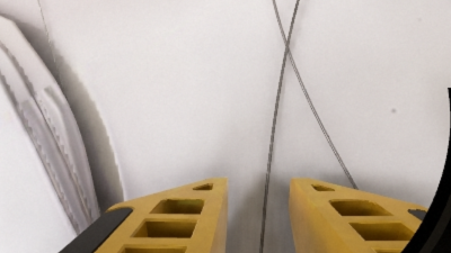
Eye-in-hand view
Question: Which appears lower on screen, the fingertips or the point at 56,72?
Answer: The fingertips are lower in the image.

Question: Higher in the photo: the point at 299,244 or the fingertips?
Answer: In the photo, the fingertips appear higher than the point at 299,244.

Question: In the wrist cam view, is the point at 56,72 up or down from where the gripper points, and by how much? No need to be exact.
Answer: Approximately 3 cm up.

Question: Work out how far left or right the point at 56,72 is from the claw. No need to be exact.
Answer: Roughly 8 cm left for the point at 56,72.

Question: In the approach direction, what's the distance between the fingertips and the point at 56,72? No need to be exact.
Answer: Still 4 cm.

